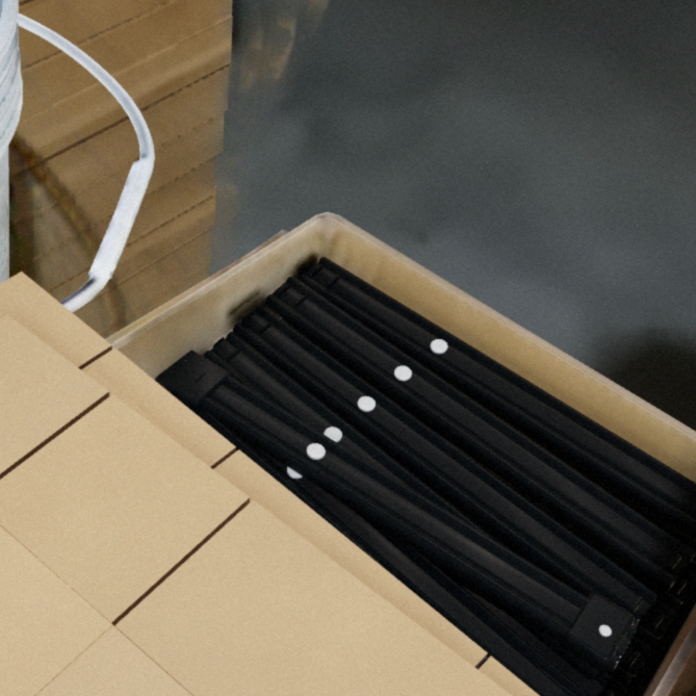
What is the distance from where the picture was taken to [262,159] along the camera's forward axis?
1749 mm

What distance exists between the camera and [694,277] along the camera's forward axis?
165.7cm

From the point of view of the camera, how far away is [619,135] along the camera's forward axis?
6.137 ft

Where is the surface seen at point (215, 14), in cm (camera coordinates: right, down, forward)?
(-13.6, -34.4, 119.9)

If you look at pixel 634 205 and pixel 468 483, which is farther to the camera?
pixel 634 205

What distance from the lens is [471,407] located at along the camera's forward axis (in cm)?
69.8

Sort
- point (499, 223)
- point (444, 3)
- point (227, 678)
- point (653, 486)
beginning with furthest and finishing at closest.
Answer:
1. point (444, 3)
2. point (499, 223)
3. point (653, 486)
4. point (227, 678)

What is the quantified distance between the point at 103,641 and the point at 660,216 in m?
1.534

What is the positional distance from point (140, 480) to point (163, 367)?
13.09 inches

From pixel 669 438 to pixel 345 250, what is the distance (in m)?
0.227

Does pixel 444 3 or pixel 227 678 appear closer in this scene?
pixel 227 678

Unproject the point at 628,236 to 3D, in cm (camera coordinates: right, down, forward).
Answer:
(39.3, -15.8, 170.3)

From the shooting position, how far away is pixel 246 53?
1940mm

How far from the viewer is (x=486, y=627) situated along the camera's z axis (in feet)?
2.032

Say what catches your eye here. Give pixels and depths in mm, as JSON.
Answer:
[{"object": "long black strip", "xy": [571, 619], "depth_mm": 610}]

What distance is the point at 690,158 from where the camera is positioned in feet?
6.053

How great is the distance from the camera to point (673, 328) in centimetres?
158.4

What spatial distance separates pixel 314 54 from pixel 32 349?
1.644 metres
